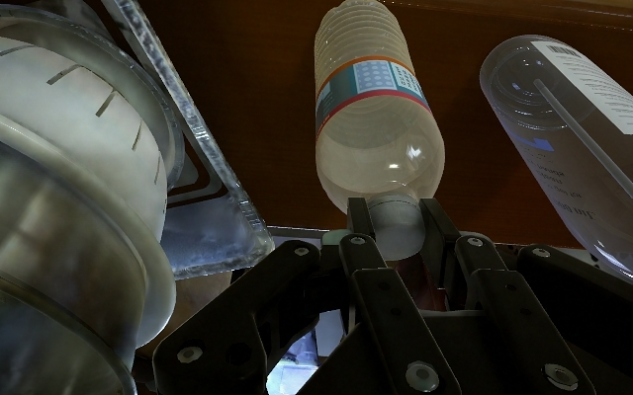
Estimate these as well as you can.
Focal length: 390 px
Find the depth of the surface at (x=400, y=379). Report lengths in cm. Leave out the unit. 7.0
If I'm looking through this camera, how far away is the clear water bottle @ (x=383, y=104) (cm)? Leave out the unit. 17.5
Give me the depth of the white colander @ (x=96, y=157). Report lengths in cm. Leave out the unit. 22.1
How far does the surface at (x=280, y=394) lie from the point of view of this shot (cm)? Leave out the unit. 179.8
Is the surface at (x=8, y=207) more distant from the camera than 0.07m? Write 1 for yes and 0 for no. 1
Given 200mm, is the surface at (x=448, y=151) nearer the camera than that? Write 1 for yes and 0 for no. 0
